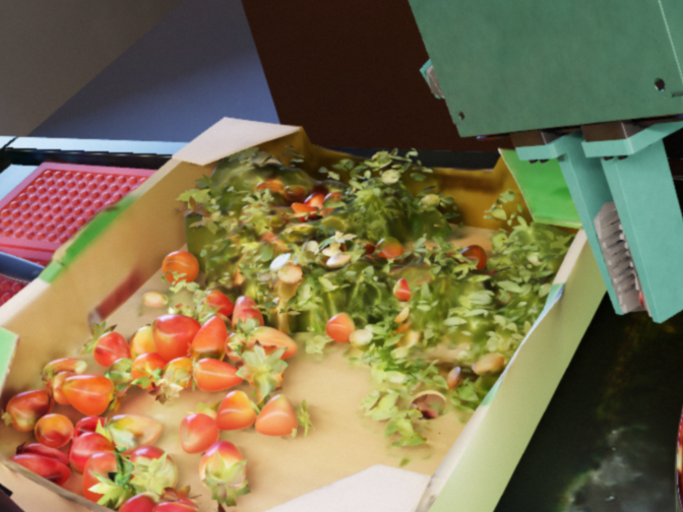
Of the strawberry at (x=104, y=352) and pixel (x=336, y=112), the one nearer the lens is the strawberry at (x=104, y=352).
Comparing pixel (x=441, y=497) with pixel (x=339, y=232), the nearer to the camera is pixel (x=441, y=497).
Pixel (x=373, y=188) has a depth from the camera of 0.59 metres.
